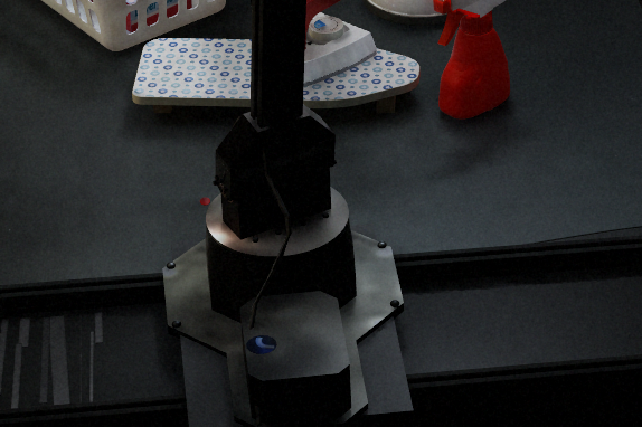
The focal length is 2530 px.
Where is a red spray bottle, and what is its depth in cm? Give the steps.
Location: (472, 64)
Endpoints: (473, 117), (476, 34)
Apparent size = √((476 - 473)² + (117 - 34)²) = 83 px
Physical size ≈ 8.5 cm
Depth = focal length · physical size / apparent size = 2530 · 8.5 / 83 = 259.1 cm
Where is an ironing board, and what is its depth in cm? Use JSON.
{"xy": [198, 83], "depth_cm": 247.9}
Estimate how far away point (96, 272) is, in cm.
228.1
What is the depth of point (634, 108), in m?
2.488
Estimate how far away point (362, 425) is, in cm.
212.0
